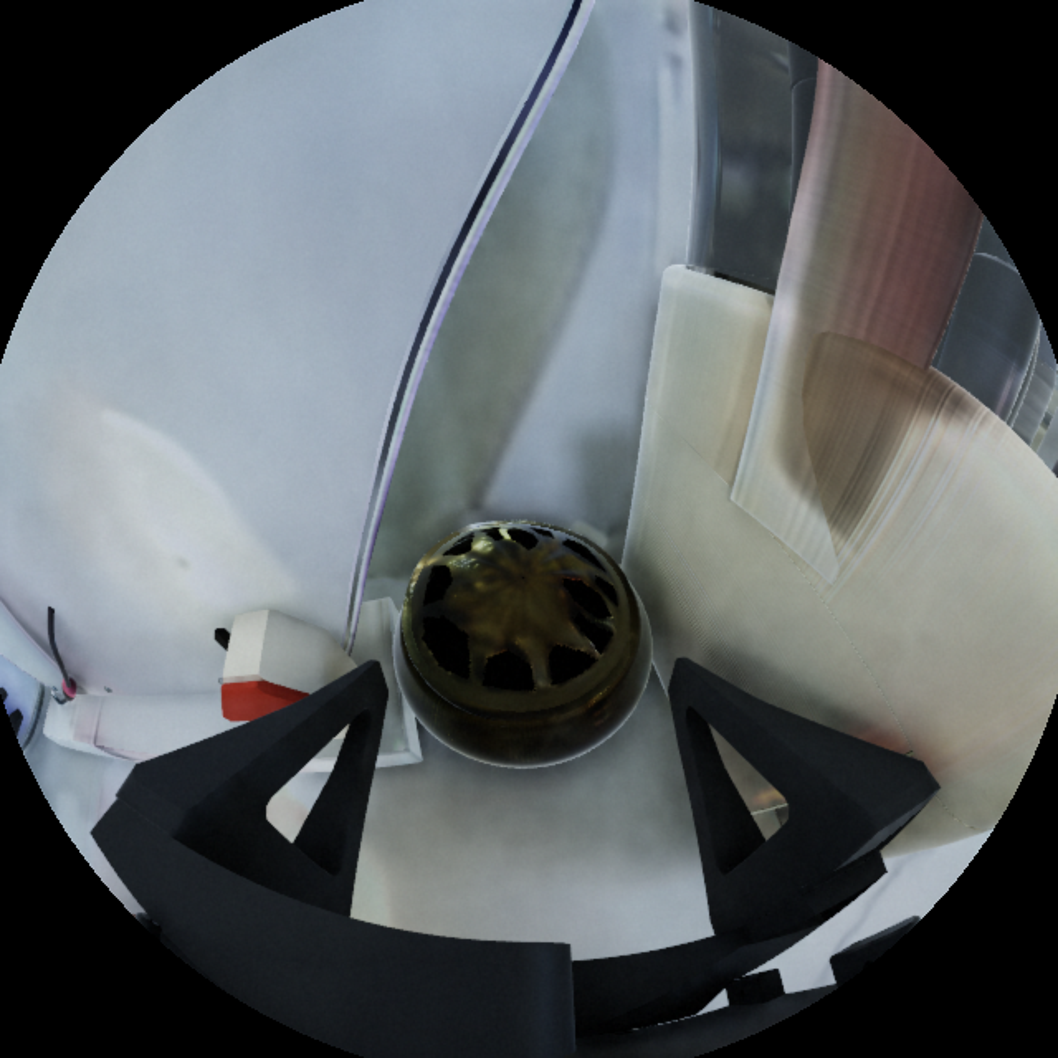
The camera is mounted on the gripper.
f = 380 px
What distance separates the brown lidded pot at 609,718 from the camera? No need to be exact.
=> roughly 4 inches
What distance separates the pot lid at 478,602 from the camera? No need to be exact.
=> roughly 4 inches
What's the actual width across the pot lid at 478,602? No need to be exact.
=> roughly 3 inches
